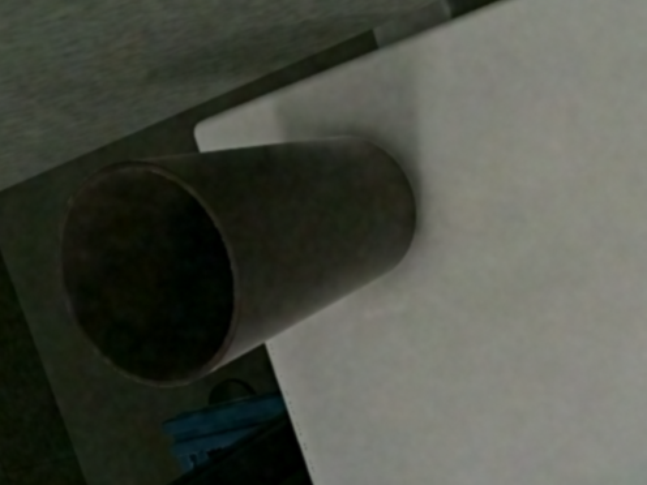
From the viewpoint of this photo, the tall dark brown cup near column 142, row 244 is 38 cm away.
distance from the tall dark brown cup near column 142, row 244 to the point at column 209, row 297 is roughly 4 cm
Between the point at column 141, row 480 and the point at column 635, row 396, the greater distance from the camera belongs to the point at column 141, row 480.
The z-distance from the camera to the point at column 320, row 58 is 111 cm.
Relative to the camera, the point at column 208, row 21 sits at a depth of 32 cm.
